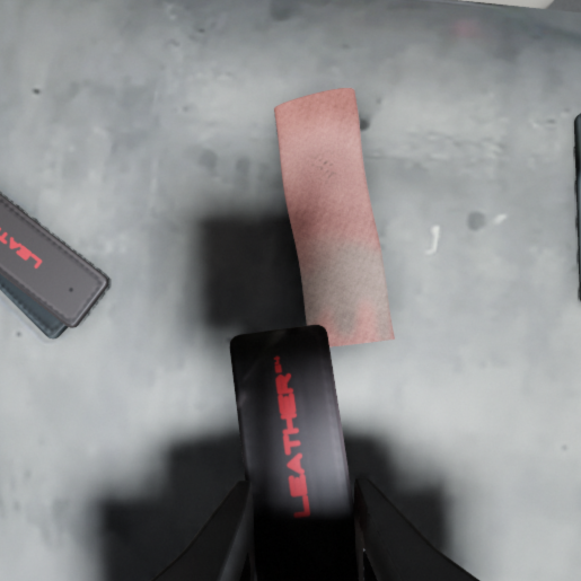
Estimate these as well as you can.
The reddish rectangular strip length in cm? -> approx. 8.5 cm
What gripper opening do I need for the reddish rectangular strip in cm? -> approx. 2.8 cm
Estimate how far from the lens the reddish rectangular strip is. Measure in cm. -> approx. 17.8 cm
